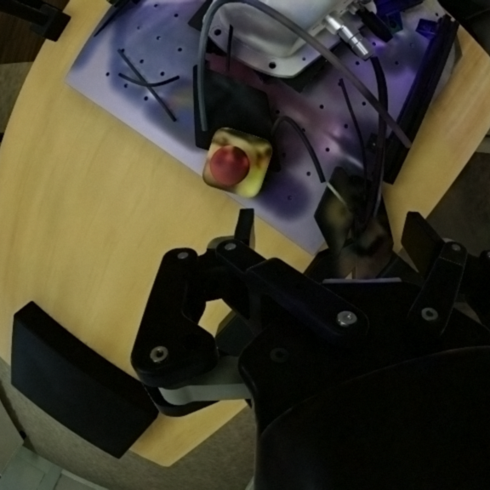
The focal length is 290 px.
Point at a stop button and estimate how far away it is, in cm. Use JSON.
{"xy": [229, 172], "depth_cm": 27.8}
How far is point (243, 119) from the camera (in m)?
0.33
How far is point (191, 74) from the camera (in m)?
0.33
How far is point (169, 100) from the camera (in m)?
0.34
